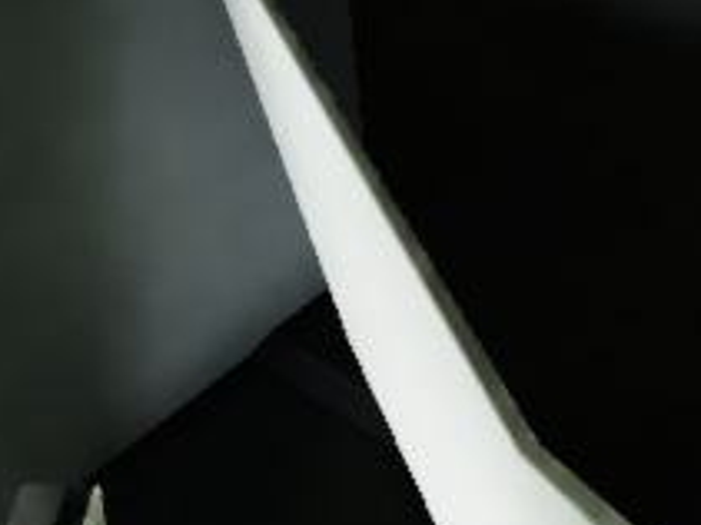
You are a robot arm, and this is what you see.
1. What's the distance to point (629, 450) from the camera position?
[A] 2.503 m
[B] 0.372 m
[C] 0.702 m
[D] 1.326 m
[B] 0.372 m
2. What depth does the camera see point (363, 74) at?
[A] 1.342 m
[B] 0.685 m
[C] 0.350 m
[C] 0.350 m
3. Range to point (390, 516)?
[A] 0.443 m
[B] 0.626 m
[A] 0.443 m
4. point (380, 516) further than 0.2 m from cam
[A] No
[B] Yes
[B] Yes
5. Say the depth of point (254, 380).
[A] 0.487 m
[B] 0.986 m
[A] 0.487 m
